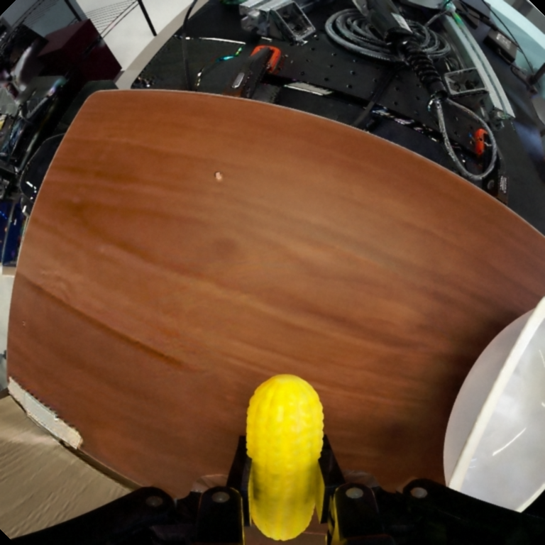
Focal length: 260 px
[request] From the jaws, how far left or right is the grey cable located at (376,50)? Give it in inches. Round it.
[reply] Looks like 4 inches right.
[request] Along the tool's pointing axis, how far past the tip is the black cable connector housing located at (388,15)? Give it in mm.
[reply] 35 millimetres along the approach axis.
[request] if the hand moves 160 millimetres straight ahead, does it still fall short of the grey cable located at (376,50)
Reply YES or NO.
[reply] NO.
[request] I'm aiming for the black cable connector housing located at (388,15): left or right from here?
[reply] From what I can see, right.
